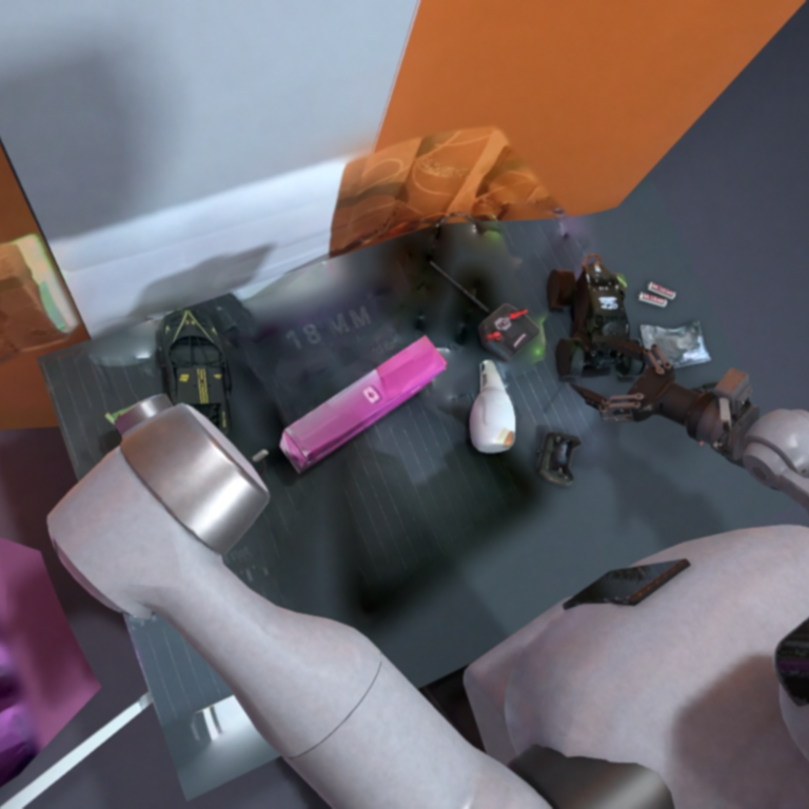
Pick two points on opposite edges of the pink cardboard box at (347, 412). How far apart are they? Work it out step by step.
Real size ≈ 26.5 cm
Endpoints: (286, 455), (437, 350)
Apparent size = √((437 − 286)² + (455 − 350)²) = 184 px
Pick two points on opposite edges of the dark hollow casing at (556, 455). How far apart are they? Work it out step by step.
Real size ≈ 7.9 cm
Endpoints: (551, 481), (561, 432)
Apparent size = √((561 − 551)² + (481 − 432)²) = 50 px
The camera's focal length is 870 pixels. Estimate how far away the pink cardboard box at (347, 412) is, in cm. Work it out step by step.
Distance = focal length × real size / apparent size = 870 × 26.5 / 184 = 125.3 cm
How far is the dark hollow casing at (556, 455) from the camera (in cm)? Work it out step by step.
Distance = focal length × real size / apparent size = 870 × 7.9 / 50 = 137.5 cm
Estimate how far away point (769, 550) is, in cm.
65.4
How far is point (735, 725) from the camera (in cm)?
57.4
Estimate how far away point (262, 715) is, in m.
0.513
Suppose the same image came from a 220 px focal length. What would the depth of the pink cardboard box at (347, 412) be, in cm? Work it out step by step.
Distance = focal length × real size / apparent size = 220 × 26.5 / 184 = 31.7 cm
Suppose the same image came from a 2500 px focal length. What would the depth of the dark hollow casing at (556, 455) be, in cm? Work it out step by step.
Distance = focal length × real size / apparent size = 2500 × 7.9 / 50 = 395.0 cm
